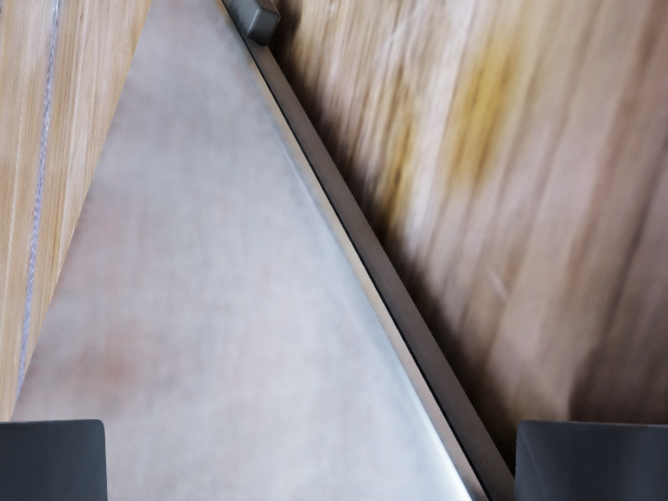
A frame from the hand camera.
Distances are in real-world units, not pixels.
Checking: how far is point x=449, y=318 from point x=50, y=192? Reply in plain English. 34.0 cm
How far does the camera sit from point x=449, y=318? Reply in plain English. The depth is 10.7 cm.
Tell me the distance from the viewpoint to point x=577, y=105. Reply in plain English. I'd estimate 8.9 cm.
Depth estimate for point x=116, y=497, please. Reply in plain English. I'd say 18.7 cm.
